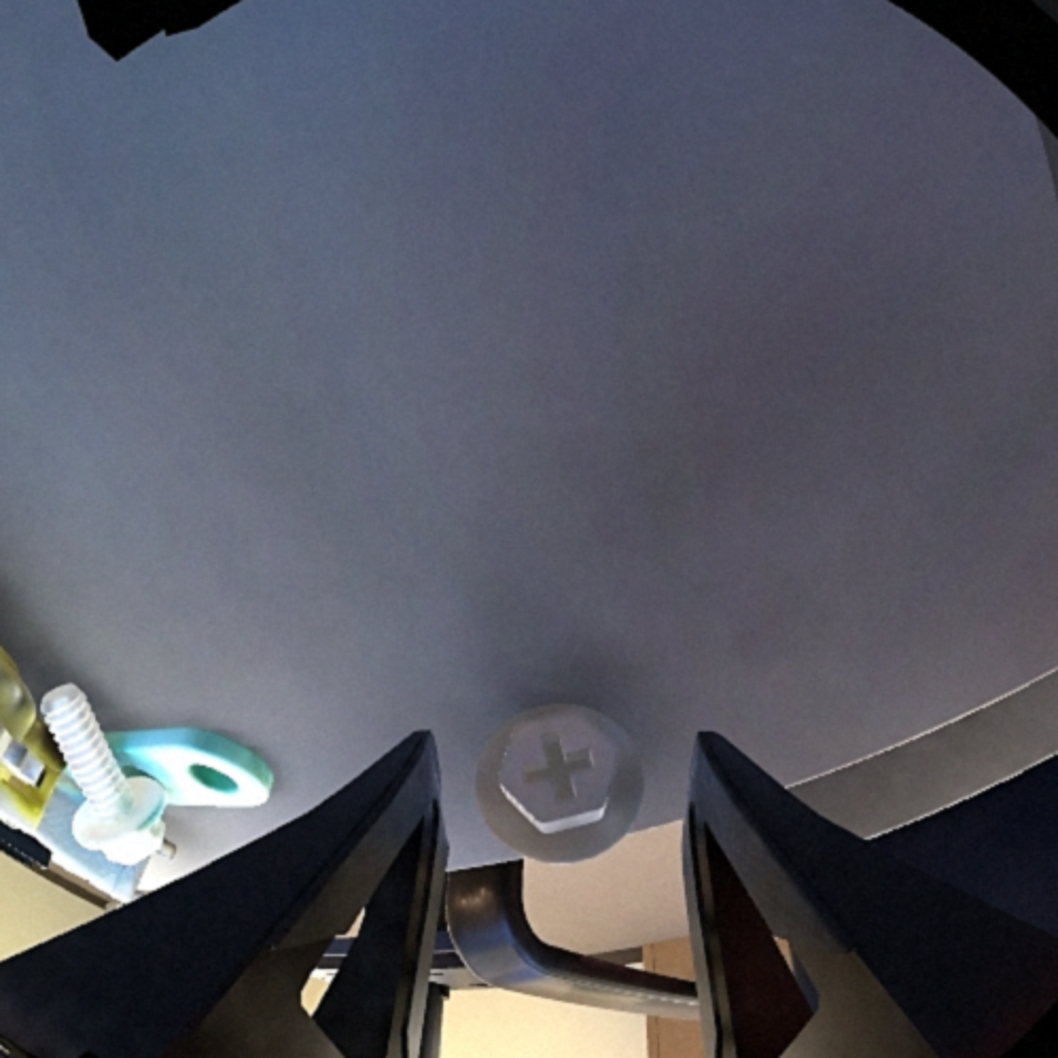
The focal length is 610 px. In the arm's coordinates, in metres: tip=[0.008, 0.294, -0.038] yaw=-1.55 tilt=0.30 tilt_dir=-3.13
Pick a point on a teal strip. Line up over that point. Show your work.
Teal strip: at (208, 753)
Going straight down, the gripper lands at: (561, 668)
Gap right in the picture: about -0.091 m
Gap up in the picture: about -0.034 m
Picture right, in the arm's axes = (cos(yaw), sin(yaw)) = (cos(-1.55), sin(-1.55)) = (0.021, -1.000)
Picture up, in the arm's axes = (-sin(yaw), cos(yaw)) = (1.000, 0.021)
Move = gap right * picture right + gap up * picture up = -0.091 * (0.021, -1.000) + (-0.034) * (1.000, 0.021) = (-0.036, 0.090) m
Target = tip + move = (0.008, 0.294) + (-0.036, 0.090) = (-0.028, 0.384) m
Length of the move = sqrt((-0.036)^2 + 0.090^2) = 0.097 m
Lined up already (within 0.02 m)? 0.097 >= 0.02, so no
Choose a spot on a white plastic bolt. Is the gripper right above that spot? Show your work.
White plastic bolt: at (130, 804)
Going straight down, the gripper lands at: (561, 668)
Gap right in the picture: about -0.125 m
Gap up in the picture: about -0.051 m
Picture right, in the arm's axes = (cos(yaw), sin(yaw)) = (cos(-1.55), sin(-1.55)) = (0.021, -1.000)
Picture up, in the arm's axes = (-sin(yaw), cos(yaw)) = (1.000, 0.021)
Move = gap right * picture right + gap up * picture up = -0.125 * (0.021, -1.000) + (-0.051) * (1.000, 0.021) = (-0.054, 0.124) m
Target = tip + move = (0.008, 0.294) + (-0.054, 0.124) = (-0.046, 0.418) m
Length of the move = sqrt((-0.054)^2 + 0.124^2) = 0.135 m
Lined up (within 0.02 m)? 0.135 >= 0.02, so no
